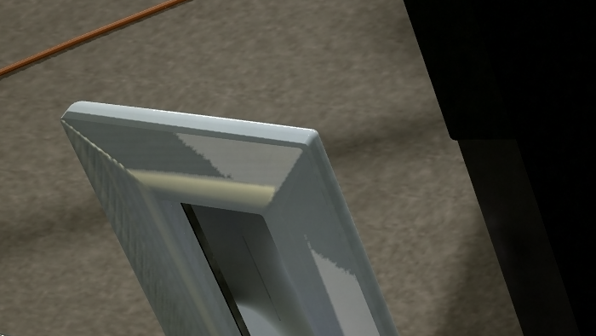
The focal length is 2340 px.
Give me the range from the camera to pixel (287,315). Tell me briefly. 0.669 metres.
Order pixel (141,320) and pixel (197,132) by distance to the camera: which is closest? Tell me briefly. Going with pixel (197,132).
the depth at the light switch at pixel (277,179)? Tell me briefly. Maybe 0.614 metres.
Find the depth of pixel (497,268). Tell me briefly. Roughly 2.461 metres.
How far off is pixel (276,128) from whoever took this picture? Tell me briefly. About 0.609 metres from the camera.
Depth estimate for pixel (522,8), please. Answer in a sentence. It's about 0.420 metres away.
